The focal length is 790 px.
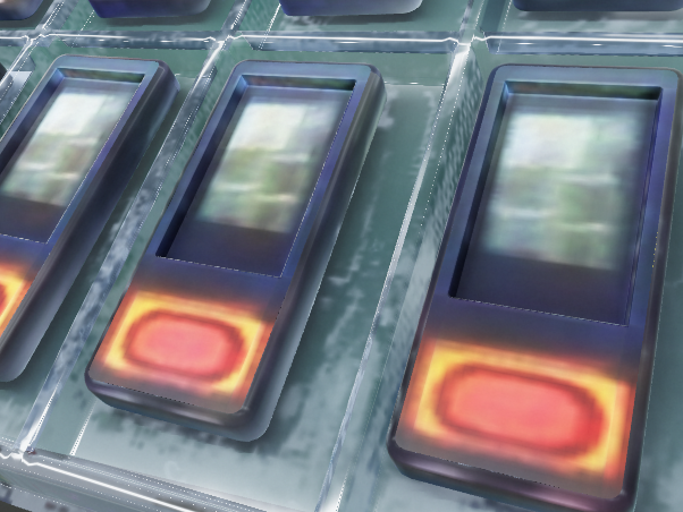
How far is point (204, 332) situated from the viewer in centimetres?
21.3

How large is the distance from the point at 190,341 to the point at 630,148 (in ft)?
0.425

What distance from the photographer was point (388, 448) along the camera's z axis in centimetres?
18.6

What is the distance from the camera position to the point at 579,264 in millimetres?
202

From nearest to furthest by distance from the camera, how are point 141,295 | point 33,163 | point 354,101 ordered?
point 141,295
point 354,101
point 33,163

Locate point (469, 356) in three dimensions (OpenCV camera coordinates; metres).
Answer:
(0.030, 0.024, 0.192)

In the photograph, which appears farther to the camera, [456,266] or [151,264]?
[151,264]

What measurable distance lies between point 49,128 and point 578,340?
0.199 m

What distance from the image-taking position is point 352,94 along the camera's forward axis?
24.7 centimetres

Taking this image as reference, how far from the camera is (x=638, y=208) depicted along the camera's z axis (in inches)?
8.13

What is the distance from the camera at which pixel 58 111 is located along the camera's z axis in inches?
11.24

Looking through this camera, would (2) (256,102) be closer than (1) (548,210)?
No

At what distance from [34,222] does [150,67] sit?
2.76 inches

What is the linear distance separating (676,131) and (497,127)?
46 mm

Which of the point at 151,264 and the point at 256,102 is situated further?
the point at 256,102

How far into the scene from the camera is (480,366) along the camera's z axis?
19.0 cm

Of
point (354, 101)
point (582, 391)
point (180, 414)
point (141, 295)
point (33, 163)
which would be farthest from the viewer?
point (33, 163)

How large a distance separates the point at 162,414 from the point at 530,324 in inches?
3.84

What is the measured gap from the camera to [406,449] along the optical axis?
183 mm

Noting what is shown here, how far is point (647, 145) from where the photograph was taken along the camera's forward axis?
0.709 ft

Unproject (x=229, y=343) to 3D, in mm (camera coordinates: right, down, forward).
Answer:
(-30, 23, 209)

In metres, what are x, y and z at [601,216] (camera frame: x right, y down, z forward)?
(0.067, -0.010, 0.208)

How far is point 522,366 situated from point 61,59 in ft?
0.693
